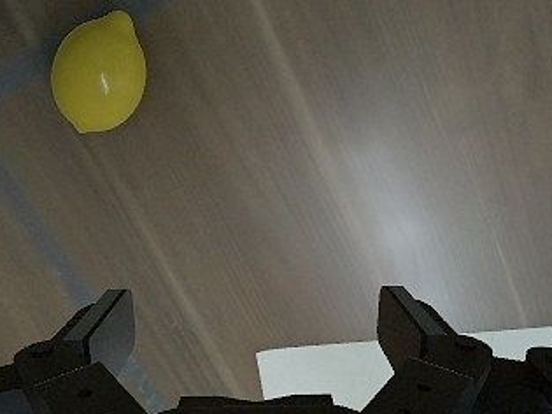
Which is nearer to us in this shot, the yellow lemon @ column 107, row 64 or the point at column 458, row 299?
the yellow lemon @ column 107, row 64
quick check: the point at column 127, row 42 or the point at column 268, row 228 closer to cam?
the point at column 127, row 42
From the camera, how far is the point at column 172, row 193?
0.364 meters
